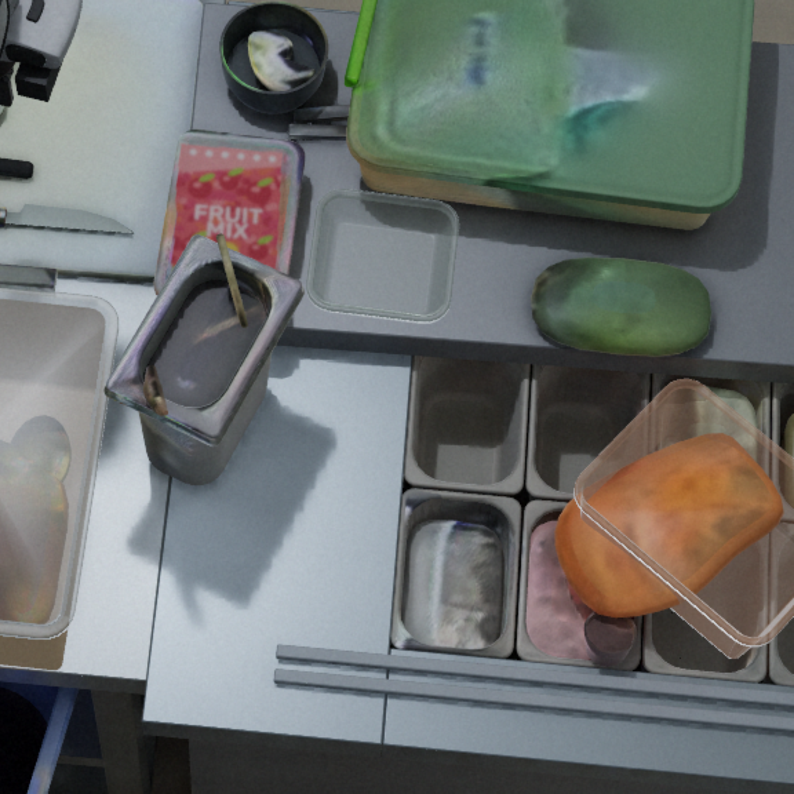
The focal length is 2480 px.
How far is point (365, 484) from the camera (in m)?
2.22
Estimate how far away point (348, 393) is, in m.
2.26
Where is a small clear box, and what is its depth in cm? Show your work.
Position in the image: (357, 244)
Edges: (311, 247), (454, 265)
Size in pixels = √((454 − 311)² + (265 − 247)²) = 144 px
Physical size ≈ 13.0 cm
Distance from the camera = focal length × physical size / size in pixels = 2480 × 13.0 / 144 = 223.9 cm
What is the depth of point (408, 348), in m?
2.26
